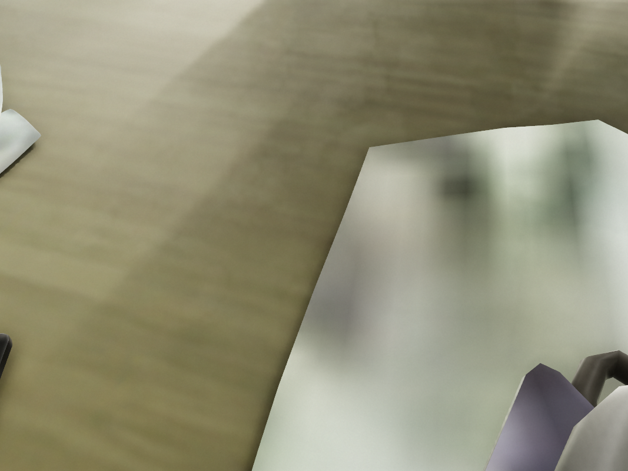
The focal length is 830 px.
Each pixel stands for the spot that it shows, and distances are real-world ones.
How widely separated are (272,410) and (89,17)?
176 millimetres

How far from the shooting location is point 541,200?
179 mm

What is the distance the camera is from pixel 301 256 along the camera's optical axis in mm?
183

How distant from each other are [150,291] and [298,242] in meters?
0.034

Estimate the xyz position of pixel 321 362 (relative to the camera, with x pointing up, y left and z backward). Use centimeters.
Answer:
(-2.4, -0.1, -15.7)

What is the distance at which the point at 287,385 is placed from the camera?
6.07 inches

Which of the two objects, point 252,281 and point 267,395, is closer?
point 267,395

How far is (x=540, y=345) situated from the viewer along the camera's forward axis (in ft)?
0.502

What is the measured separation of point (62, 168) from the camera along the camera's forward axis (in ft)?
0.716

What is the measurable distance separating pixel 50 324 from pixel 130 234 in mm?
29

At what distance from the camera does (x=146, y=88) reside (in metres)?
0.240

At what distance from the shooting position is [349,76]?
229 mm

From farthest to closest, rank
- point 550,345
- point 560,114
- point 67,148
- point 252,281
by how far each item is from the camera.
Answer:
point 67,148 > point 560,114 > point 252,281 > point 550,345

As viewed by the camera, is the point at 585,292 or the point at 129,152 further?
the point at 129,152

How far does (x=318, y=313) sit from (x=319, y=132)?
63 millimetres

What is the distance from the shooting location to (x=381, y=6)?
252mm

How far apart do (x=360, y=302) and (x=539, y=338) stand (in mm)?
36

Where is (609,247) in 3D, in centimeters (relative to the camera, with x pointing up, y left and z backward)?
(-0.2, -6.0, -16.6)

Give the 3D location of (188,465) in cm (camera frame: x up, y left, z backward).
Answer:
(-4.2, 2.3, -15.0)

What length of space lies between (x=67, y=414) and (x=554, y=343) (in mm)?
94

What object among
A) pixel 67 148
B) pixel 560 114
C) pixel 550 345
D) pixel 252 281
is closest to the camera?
pixel 550 345

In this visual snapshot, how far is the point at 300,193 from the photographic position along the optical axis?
19.7cm

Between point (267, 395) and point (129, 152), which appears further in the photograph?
point (129, 152)
